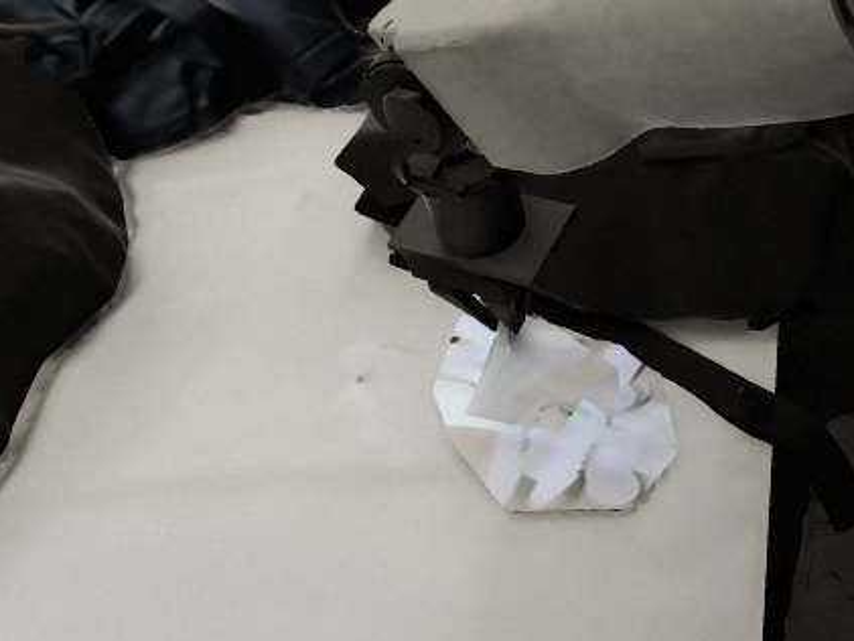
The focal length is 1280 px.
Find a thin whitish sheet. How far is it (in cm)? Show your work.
Location: (540, 368)
Opposite edges: (486, 359), (612, 407)
Span in the image = sqrt((612 - 486)^2 + (407 - 359)^2) = 135 px
Actual span ≈ 9.6 cm
Distance = focal length * actual span / span in the image = 1280 * 9.6 / 135 = 91.0 cm
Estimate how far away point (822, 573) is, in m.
1.405
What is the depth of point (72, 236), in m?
1.056
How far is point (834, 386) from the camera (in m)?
2.026
